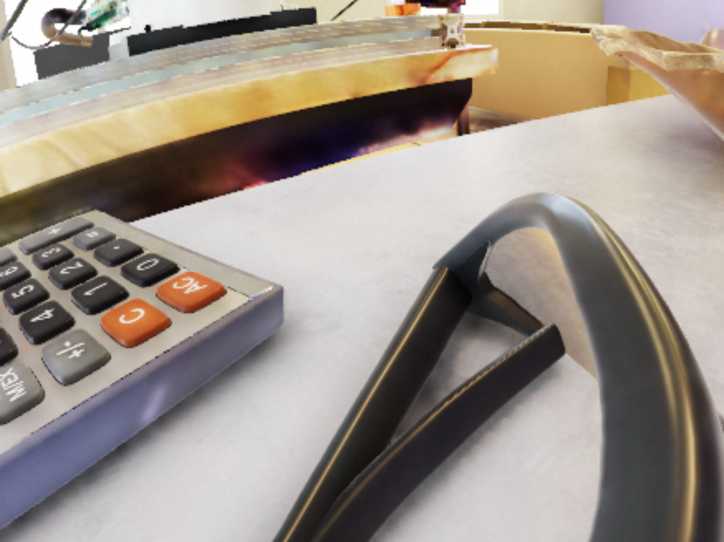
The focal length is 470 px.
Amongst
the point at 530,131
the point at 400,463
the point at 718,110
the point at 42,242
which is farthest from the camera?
the point at 530,131

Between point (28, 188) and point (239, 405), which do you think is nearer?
point (239, 405)

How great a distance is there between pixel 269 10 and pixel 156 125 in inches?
5.55

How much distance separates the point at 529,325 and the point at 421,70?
39.6 centimetres

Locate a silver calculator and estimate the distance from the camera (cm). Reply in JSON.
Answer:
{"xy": [98, 353], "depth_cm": 7.2}

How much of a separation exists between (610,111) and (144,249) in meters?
0.280

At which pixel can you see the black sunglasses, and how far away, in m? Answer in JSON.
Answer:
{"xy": [655, 453], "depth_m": 0.017}

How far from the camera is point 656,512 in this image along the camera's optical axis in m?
0.014

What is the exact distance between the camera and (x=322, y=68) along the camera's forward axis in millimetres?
370

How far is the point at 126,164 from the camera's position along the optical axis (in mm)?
318

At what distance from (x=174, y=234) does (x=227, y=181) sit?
23.0cm

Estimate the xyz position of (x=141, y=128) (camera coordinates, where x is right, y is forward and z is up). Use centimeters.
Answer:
(-16.2, 30.7, 10.0)

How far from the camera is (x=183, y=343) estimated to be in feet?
0.258

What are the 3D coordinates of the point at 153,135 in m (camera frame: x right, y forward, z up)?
(-0.155, 0.314, 0.097)

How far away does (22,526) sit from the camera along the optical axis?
5.7 centimetres

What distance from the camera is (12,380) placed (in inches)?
2.55

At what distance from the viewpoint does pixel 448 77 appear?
44.9 cm

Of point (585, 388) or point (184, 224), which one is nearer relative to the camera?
point (585, 388)

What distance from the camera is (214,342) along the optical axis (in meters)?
0.083
